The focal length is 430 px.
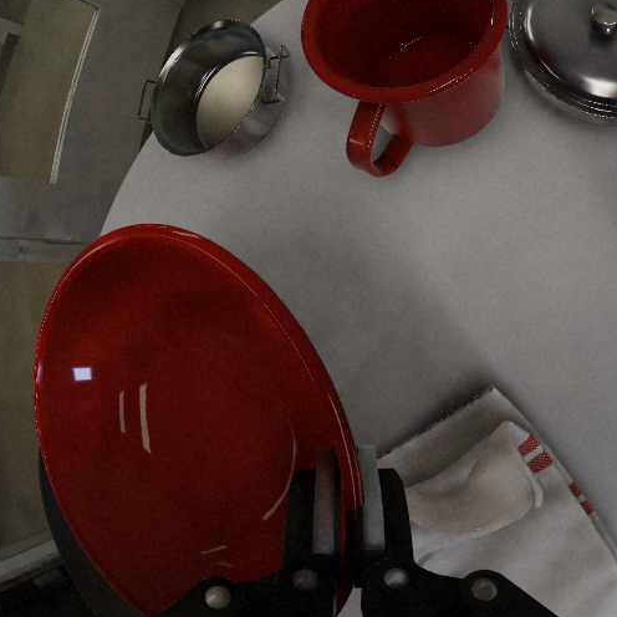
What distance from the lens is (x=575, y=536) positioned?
0.180m

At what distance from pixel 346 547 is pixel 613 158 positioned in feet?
0.722

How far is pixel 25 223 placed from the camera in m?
1.037

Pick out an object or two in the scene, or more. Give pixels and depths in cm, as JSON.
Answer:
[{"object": "round steel lid", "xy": [567, 15], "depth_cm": 15.0}, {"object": "red mug", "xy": [417, 71], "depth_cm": 22.0}, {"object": "small steel pan", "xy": [560, 102], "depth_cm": 17.4}]

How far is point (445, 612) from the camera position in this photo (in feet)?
0.233

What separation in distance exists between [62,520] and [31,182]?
103.1 cm

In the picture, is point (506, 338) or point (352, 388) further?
point (352, 388)

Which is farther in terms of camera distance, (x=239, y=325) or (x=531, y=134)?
(x=531, y=134)

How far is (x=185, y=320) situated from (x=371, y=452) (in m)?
0.102

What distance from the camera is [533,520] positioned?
193 mm

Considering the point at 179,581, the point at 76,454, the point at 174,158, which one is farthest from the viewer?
the point at 174,158

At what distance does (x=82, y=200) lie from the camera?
3.928ft

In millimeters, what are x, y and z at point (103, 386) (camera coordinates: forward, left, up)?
(188, 98, -37)

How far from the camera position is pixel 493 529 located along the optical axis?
17.2 centimetres

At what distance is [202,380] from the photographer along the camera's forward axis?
0.184 m

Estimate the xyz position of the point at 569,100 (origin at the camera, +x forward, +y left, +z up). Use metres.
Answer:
(0.162, -0.123, 0.100)

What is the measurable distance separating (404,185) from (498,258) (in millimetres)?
66

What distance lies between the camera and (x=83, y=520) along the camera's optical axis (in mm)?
167
